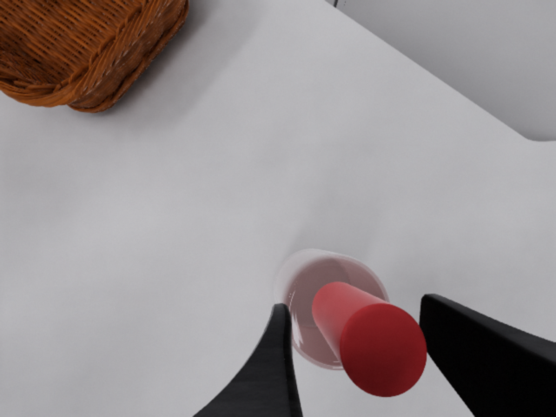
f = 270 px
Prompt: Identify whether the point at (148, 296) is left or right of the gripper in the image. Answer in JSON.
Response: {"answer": "left"}

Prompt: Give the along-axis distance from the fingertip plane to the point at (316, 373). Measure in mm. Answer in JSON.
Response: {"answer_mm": 88}

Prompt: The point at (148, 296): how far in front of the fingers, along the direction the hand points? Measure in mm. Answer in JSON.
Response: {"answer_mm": 112}

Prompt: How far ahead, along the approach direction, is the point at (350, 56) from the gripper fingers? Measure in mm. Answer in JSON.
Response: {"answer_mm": 188}

